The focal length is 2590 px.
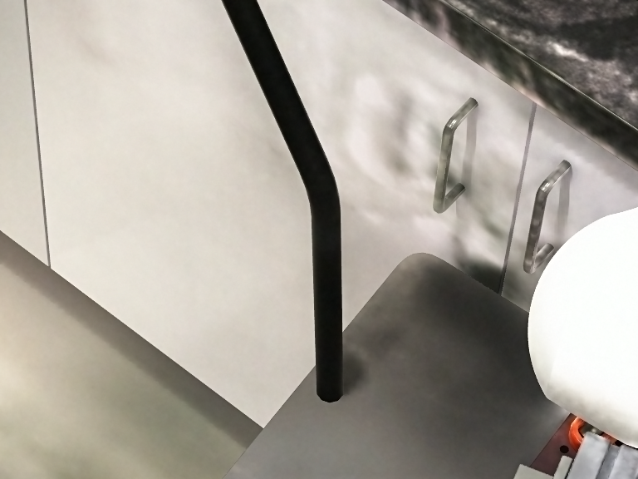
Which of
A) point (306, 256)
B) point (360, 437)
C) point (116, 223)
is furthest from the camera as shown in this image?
point (116, 223)

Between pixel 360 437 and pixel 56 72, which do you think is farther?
pixel 56 72

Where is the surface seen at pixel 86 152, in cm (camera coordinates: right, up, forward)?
(-20.2, 7.5, 225.3)

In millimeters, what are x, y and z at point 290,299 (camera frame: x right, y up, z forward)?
(-24, -51, 2178)

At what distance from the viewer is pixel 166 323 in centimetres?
238.4

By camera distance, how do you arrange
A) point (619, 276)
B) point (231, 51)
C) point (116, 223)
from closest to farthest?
point (619, 276) < point (231, 51) < point (116, 223)

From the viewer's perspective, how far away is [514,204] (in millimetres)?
1834

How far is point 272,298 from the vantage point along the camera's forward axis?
219.9cm

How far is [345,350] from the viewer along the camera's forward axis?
1.695 m

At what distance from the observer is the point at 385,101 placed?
6.091ft

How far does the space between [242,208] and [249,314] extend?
0.515 ft

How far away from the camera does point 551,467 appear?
164.0 cm

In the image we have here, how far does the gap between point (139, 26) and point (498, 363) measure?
19.33 inches

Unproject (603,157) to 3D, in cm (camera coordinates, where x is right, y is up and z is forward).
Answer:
(18.8, 5.4, 171.7)

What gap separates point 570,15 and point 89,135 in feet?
2.094

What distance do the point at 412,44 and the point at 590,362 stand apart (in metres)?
0.612

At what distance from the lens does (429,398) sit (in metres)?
1.678

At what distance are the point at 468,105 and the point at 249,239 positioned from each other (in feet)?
1.386

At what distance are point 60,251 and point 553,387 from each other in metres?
1.267

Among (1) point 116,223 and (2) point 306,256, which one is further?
(1) point 116,223

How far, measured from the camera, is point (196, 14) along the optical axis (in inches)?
77.05

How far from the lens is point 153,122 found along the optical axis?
6.980ft

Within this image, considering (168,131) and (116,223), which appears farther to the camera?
(116,223)
